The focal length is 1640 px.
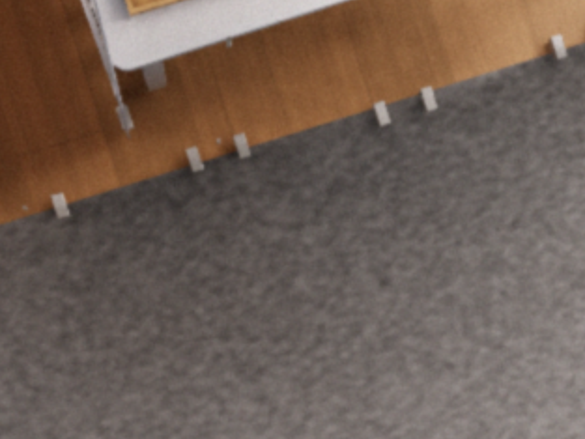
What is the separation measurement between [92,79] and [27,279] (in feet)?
1.456

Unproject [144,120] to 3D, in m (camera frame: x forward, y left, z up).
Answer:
(3.514, 0.312, 0.210)

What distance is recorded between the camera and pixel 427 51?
3553 millimetres

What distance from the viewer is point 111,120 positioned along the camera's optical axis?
11.516 feet

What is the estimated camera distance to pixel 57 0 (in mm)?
3516

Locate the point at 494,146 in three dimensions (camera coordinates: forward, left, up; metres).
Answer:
(3.546, -0.437, 0.158)

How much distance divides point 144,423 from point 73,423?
148 millimetres

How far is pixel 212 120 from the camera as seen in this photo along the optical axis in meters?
3.521

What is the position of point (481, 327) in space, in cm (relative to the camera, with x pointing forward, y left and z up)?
(352.5, -40.7, -23.4)

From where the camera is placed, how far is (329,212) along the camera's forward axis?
3520 mm

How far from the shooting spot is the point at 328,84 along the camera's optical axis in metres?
3.538

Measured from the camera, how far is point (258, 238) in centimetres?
350.9

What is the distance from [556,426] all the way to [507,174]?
55.6 cm

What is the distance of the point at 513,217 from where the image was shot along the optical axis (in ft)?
11.616

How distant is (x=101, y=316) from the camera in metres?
3.484

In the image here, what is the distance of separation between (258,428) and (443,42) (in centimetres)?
92.2

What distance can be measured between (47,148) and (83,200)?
133 millimetres
